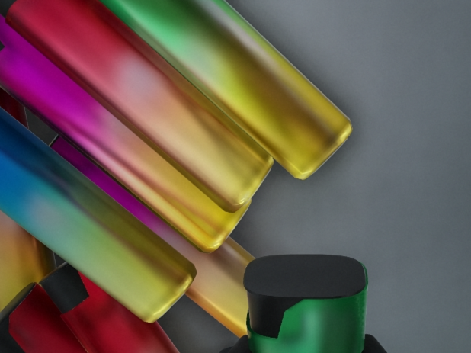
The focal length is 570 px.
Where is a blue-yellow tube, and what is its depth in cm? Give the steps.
Pixel: (110, 230)
Opposite edges: (47, 246), (96, 185)
Apparent span = sqrt((96 - 47)^2 + (246 - 185)^2) = 78 px
Real span ≈ 2.0 cm
Depth = focal length * real span / apparent span = 570 * 2.0 / 78 = 14.6 cm
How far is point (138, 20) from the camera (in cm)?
13.8
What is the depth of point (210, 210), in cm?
14.7
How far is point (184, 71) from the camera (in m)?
0.142
